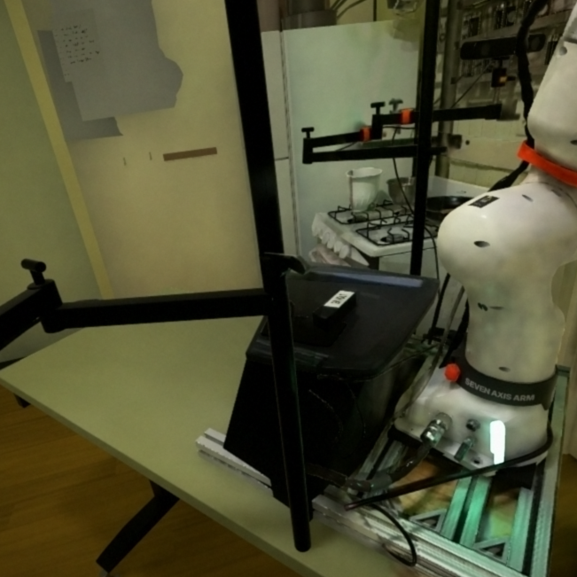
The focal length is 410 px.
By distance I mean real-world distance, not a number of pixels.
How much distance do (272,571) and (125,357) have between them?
3.060 ft

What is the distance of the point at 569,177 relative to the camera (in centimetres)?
47.5

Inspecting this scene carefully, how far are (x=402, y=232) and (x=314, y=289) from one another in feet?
3.176

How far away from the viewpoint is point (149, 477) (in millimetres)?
710

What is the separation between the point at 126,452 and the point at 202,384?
0.224 m

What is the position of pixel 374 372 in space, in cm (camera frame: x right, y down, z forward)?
(11.4, 11.4, 54.9)

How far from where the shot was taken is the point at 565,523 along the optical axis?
4.784ft

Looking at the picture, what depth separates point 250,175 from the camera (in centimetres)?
34.7

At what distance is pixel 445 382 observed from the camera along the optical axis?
2.077ft

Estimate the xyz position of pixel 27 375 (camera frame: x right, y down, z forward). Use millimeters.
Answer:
(-673, 225, 1016)

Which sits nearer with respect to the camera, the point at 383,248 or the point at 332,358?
the point at 332,358

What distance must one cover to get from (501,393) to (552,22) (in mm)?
1270

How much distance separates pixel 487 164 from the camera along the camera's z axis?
1733mm

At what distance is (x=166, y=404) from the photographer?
85.8cm

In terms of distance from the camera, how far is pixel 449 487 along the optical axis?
0.619 metres

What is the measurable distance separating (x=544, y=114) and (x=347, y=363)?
0.351 metres

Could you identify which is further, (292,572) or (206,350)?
(292,572)

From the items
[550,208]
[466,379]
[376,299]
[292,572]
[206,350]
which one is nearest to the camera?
[550,208]

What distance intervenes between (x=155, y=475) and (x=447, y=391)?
50.5cm

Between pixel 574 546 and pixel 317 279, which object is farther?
pixel 574 546

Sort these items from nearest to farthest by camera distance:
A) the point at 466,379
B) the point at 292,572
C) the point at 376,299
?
1. the point at 466,379
2. the point at 376,299
3. the point at 292,572

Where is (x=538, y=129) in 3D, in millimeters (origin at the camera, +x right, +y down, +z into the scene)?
(254, -161, 439)

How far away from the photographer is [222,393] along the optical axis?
2.873ft
